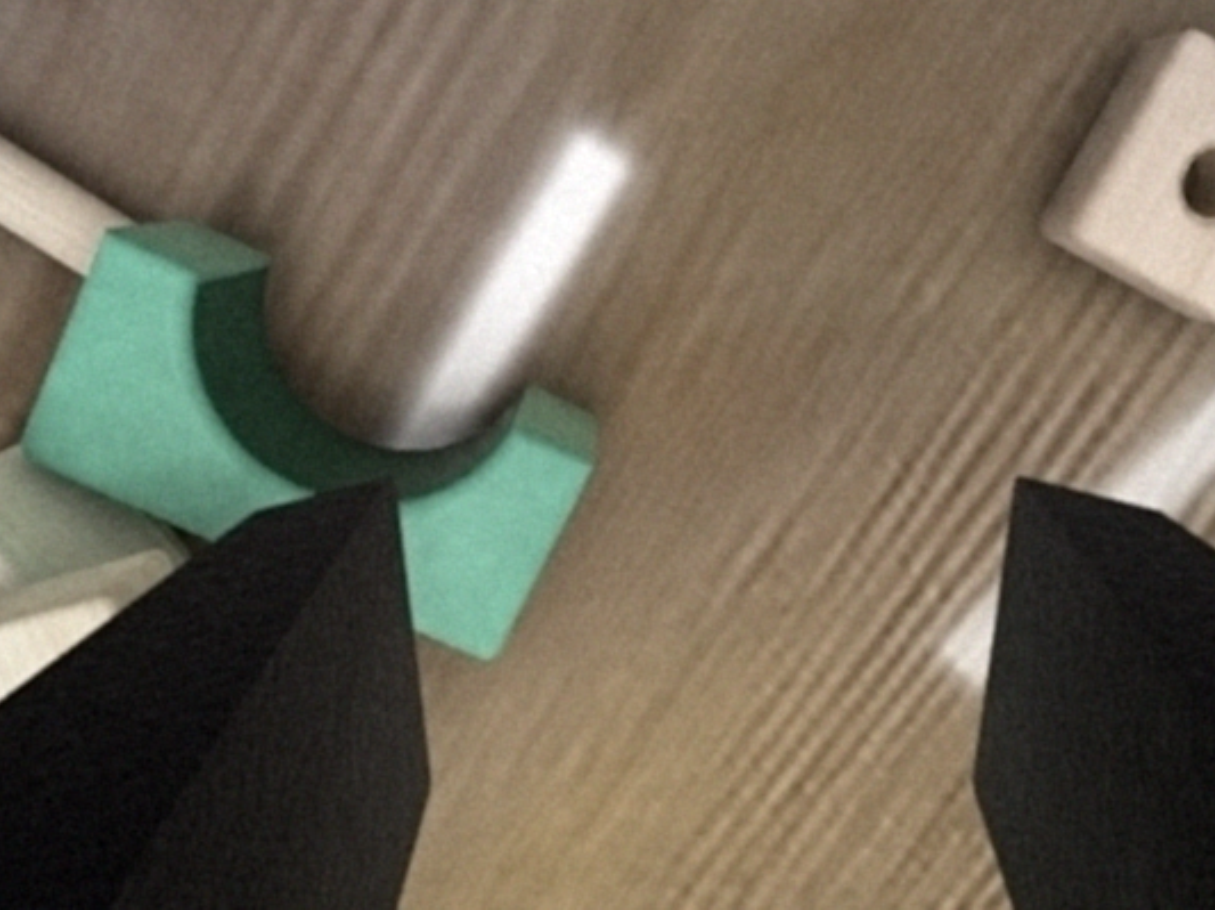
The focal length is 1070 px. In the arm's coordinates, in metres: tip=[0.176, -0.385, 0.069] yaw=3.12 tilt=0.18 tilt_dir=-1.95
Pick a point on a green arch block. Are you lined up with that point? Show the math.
Green arch block: at (176, 366)
Spot straight below the gripper: (653, 401)
Error right in the picture ≈ -0.054 m
Error up in the picture ≈ 0.011 m
Picture right, in the arm's axes = (cos(yaw), sin(yaw)) = (cos(3.12), sin(3.12)) = (-1.000, 0.022)
Picture up, in the arm's axes = (-sin(yaw), cos(yaw)) = (-0.022, -1.000)
Move = error right × picture right + error up × picture up = -0.054 × (-1.000, 0.022) + 0.011 × (-0.022, -1.000) = (0.054, -0.012) m
Goal = tip + move = (0.176, -0.385) + (0.054, -0.012) = (0.230, -0.397) m
Length of the move = √(0.054² + (-0.012)²) = 0.055 m
Lined up (within 0.02 m)? 0.055 ≥ 0.02, so no
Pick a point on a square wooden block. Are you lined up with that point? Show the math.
Square wooden block: at (1159, 122)
Spot straight below the gripper: (653, 401)
Error right in the picture ≈ 0.063 m
Error up in the picture ≈ 0.037 m
Picture right, in the arm's axes = (cos(yaw), sin(yaw)) = (cos(3.12), sin(3.12)) = (-1.000, 0.022)
Picture up, in the arm's axes = (-sin(yaw), cos(yaw)) = (-0.022, -1.000)
Move = error right × picture right + error up × picture up = 0.063 × (-1.000, 0.022) + 0.037 × (-0.022, -1.000) = (-0.064, -0.036) m
Goal = tip + move = (0.176, -0.385) + (-0.064, -0.036) = (0.112, -0.421) m
Length of the move = √((-0.064)² + (-0.036)²) = 0.073 m
Lined up (within 0.02 m)? 0.073 ≥ 0.02, so no
